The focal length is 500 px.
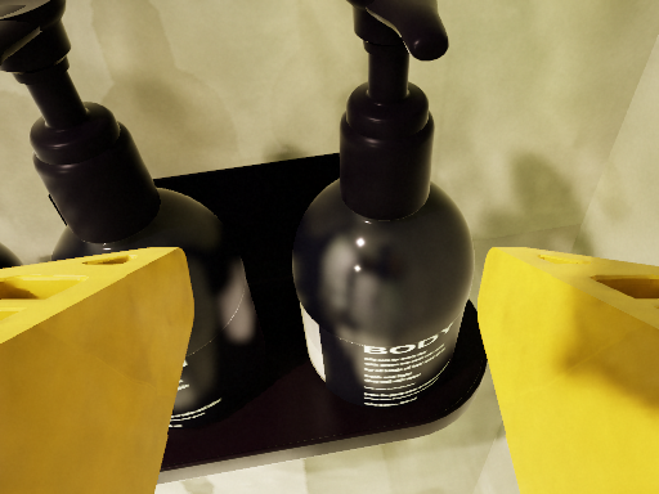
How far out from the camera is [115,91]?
7.31 inches

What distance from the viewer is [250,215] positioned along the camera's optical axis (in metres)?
0.232

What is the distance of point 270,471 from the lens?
1.472 feet

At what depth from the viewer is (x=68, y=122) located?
0.134 m

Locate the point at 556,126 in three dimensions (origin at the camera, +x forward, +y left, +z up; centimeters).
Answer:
(22.9, -10.3, 5.5)

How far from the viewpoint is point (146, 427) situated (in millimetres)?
68

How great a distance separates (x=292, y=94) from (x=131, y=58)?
59mm

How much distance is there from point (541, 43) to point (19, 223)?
0.230 metres

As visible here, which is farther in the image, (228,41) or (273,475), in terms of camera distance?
(273,475)

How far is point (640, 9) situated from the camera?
0.642 feet

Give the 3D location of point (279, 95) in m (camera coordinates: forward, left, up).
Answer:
(0.197, 0.019, 0.059)

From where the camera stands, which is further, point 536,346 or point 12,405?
point 536,346

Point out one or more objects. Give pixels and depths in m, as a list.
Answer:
- body wash bottle (375, 335): 0.168 m

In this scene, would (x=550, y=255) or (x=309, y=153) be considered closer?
(x=550, y=255)

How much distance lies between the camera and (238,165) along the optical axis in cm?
21.7

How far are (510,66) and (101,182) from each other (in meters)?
0.160

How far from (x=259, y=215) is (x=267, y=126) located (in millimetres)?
45

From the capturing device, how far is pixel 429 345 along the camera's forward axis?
180 mm
